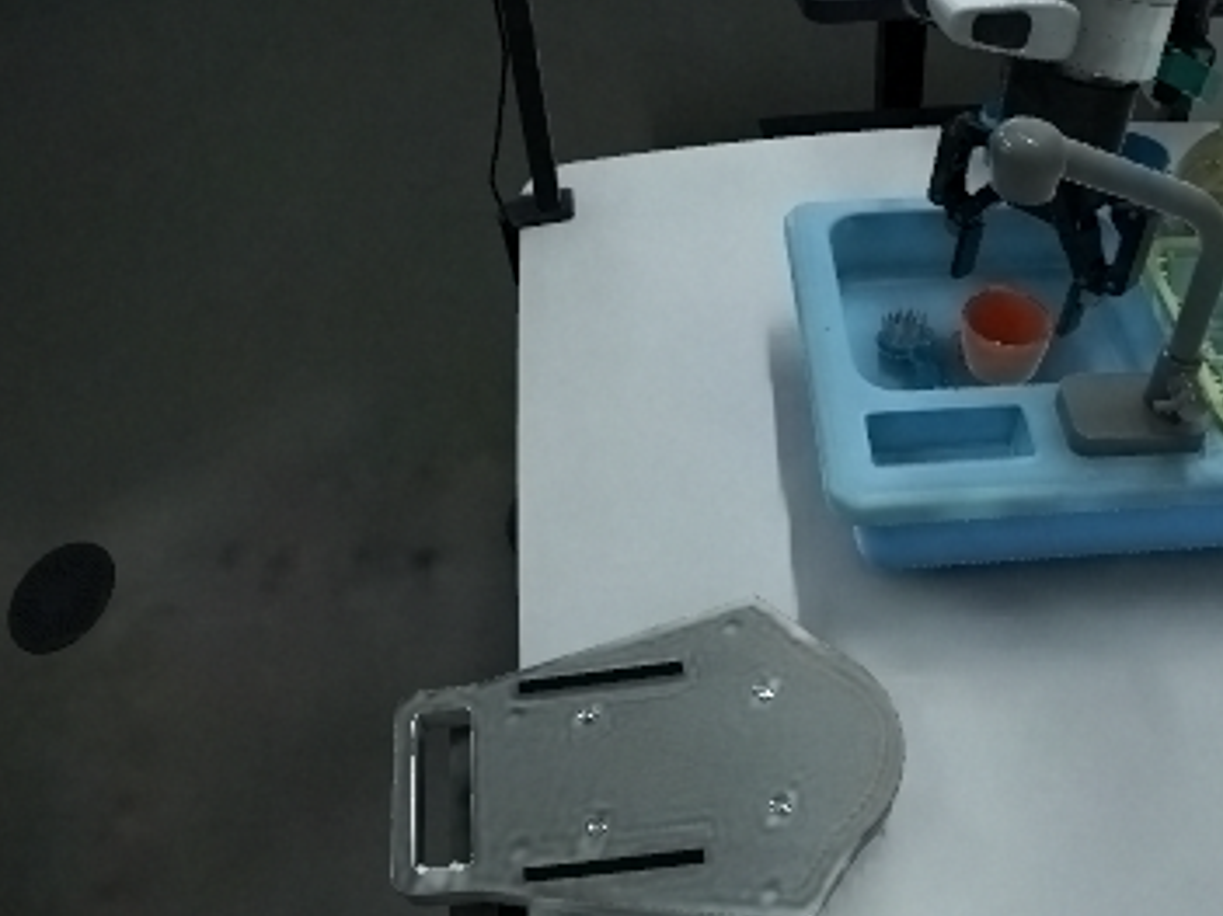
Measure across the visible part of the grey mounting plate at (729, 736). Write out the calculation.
Physical size ~ 27.7 cm
Edges: (394, 786), (905, 756)
Apparent size = sqrt((905 - 394)**2 + (786 - 756)**2) = 512 px
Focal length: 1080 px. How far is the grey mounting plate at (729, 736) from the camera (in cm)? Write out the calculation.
Depth = focal length * physical size / apparent size = 1080 * 27.7 / 512 = 58.4 cm
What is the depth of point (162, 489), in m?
1.64
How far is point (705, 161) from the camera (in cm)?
89.4
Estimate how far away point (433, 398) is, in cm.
168.1
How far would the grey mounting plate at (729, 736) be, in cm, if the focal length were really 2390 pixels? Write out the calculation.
Depth = focal length * physical size / apparent size = 2390 * 27.7 / 512 = 129.3 cm
